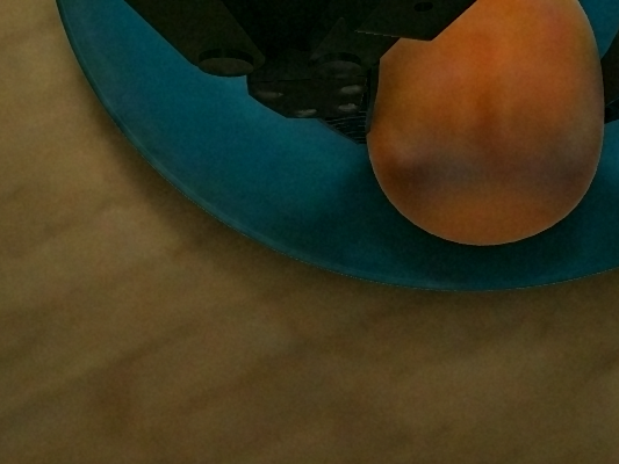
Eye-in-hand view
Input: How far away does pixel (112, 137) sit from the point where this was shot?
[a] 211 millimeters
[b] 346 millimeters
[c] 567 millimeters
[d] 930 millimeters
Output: [a] 211 millimeters
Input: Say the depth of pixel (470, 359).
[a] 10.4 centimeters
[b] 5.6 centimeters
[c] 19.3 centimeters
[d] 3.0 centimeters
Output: [c] 19.3 centimeters
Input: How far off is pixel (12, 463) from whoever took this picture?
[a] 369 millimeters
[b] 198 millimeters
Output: [b] 198 millimeters
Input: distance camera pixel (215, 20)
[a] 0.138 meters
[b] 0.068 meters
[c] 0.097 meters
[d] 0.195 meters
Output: [c] 0.097 meters
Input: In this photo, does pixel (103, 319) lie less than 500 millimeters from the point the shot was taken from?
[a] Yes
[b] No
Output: [a] Yes
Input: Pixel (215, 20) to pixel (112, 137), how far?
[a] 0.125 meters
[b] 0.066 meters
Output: [a] 0.125 meters
